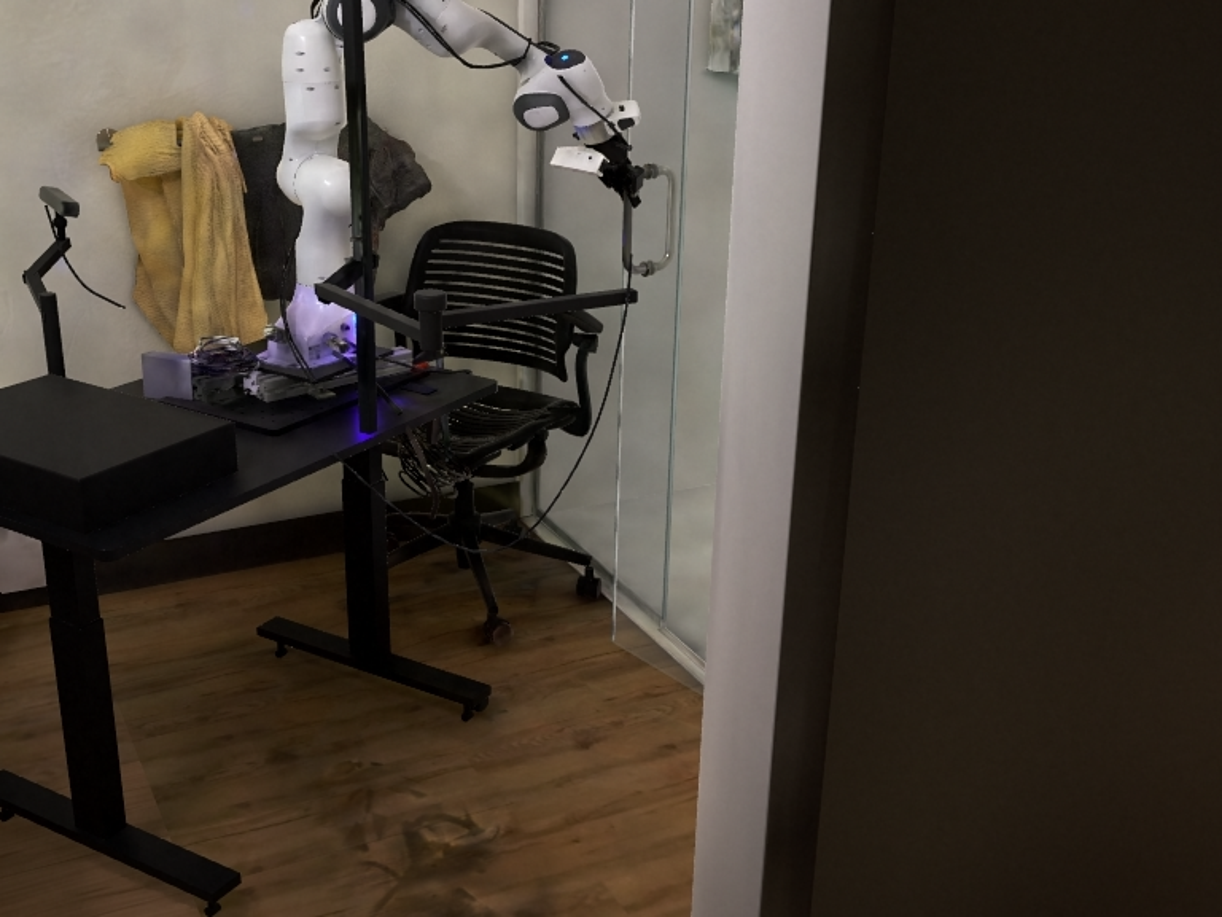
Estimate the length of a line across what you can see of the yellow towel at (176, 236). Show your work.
Physical size ≈ 26.7 cm
Opposite edges: (135, 246), (246, 222)
Size in the image = √((246 - 135)² + (246 - 222)²) = 114 px
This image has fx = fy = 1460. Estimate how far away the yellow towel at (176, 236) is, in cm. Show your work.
Distance from the camera = focal length × physical size / size in the image = 1460 × 26.7 / 114 = 341.9 cm
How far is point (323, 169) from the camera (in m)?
2.71
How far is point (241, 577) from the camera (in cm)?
377.0
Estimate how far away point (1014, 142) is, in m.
1.35
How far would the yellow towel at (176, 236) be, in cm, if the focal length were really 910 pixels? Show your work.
Distance from the camera = focal length × physical size / size in the image = 910 × 26.7 / 114 = 213.1 cm
